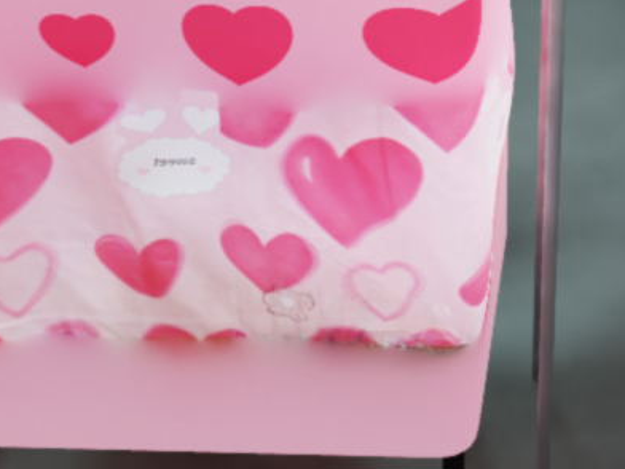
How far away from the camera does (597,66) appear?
19.608 feet

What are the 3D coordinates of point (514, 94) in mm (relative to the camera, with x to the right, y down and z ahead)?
(466, -322, 5918)

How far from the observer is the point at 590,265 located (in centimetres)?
551.7

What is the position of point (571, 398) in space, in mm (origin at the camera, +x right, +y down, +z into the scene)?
(531, 335, 5251)

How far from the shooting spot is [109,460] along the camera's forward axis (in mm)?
5187

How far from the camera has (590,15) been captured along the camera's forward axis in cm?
610.8

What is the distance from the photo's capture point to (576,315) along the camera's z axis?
213.21 inches

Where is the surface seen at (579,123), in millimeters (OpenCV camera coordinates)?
(609, -253, 5839)

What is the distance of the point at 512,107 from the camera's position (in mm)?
5887

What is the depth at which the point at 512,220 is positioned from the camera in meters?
5.62

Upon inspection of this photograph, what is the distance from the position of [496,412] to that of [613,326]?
13.57 inches

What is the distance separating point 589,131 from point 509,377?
774 mm

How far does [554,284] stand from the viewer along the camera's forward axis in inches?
163.58

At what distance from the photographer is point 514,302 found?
17.880 feet
